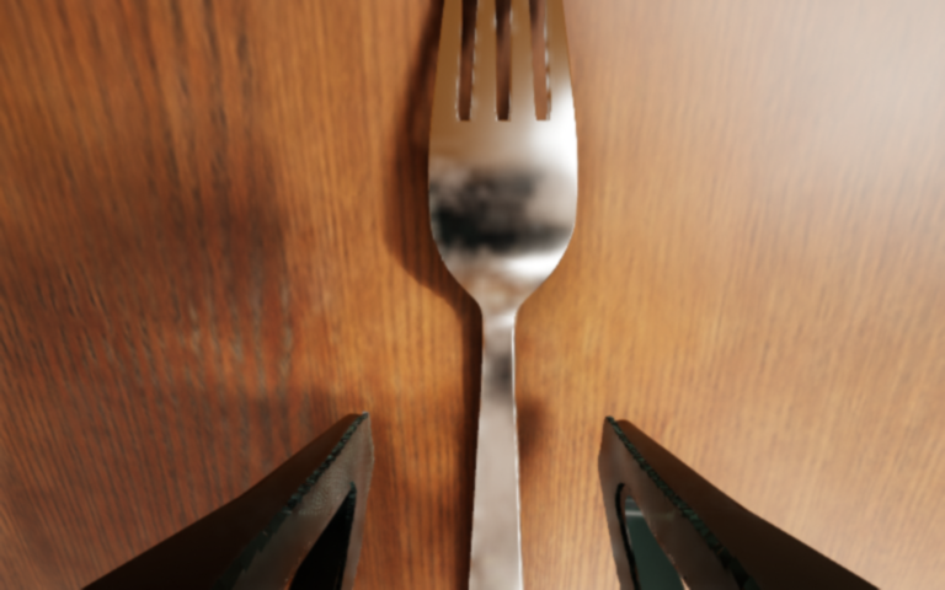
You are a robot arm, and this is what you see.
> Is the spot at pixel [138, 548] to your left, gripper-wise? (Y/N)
Y.
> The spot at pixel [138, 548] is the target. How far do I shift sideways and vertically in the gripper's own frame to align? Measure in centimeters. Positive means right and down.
-10.2, 5.5
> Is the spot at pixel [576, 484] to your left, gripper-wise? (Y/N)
N.
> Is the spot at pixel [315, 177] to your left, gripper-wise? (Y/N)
Y.
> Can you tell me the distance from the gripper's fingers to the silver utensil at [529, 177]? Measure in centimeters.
5.5
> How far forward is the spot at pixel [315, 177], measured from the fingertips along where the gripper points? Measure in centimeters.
2.4
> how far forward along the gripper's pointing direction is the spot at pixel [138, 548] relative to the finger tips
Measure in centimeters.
1.2
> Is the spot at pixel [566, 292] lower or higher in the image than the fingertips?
Higher.
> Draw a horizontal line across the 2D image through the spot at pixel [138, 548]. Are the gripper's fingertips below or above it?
Above.
